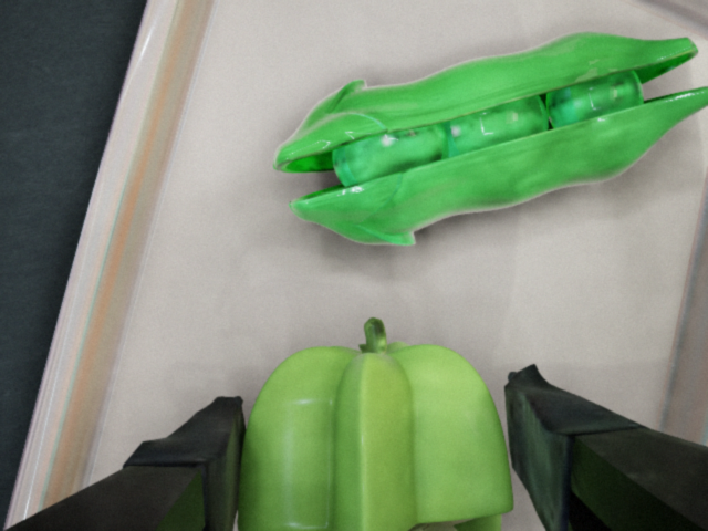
Tell me the distance from the viewpoint to point [204, 381].
Answer:
188 millimetres
Point [106, 362] is how far from the camera?
Answer:
185 millimetres
Guess how far point [454, 496] is from the lens.
Answer:
144 millimetres
Estimate depth: point [562, 399].
Answer:
139 millimetres
